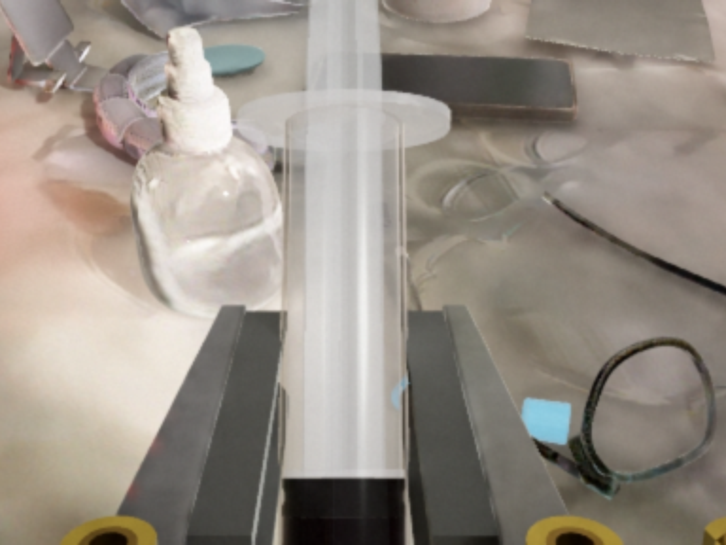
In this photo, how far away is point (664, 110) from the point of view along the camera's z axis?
22.48 inches

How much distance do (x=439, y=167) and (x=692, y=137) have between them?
6.00 inches

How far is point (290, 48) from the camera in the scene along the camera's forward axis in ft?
2.139

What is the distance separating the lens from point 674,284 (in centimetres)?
42.1

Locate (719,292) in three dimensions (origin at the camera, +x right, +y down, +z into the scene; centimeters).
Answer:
(15.4, 0.9, 40.8)

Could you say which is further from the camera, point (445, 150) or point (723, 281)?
point (445, 150)

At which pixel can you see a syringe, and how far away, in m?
[329, 256], 0.152 m

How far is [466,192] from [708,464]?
203mm

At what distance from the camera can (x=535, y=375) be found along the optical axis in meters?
0.369

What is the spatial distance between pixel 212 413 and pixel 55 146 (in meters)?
0.434

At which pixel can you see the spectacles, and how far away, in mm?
[664, 396], 312 mm

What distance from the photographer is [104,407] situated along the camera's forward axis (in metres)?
0.352

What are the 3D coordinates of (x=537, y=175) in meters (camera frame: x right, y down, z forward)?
(0.093, -0.052, 0.503)

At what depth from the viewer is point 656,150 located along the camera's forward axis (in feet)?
1.732

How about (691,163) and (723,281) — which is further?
(691,163)

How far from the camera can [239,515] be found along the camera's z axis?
11.0 cm

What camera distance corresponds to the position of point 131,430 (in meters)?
0.342

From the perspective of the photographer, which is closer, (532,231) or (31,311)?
(31,311)

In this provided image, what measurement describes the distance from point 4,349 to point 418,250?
0.187 meters
